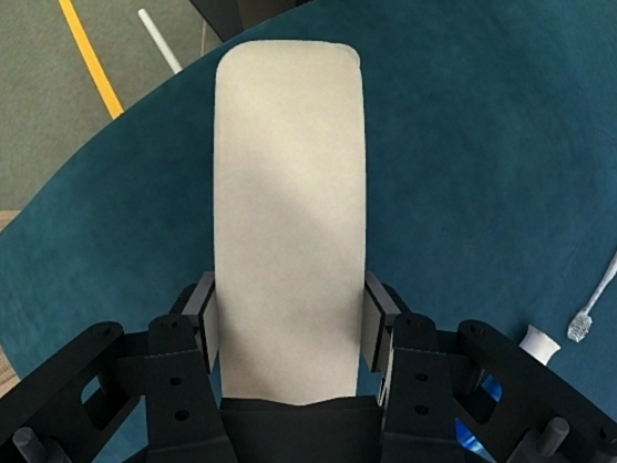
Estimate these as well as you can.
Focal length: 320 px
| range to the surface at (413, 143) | 19.2 cm |
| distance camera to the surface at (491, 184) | 19.8 cm |
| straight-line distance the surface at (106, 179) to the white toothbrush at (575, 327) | 38.1 cm |
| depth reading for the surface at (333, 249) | 10.6 cm |
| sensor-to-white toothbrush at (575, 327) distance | 20.4 cm |
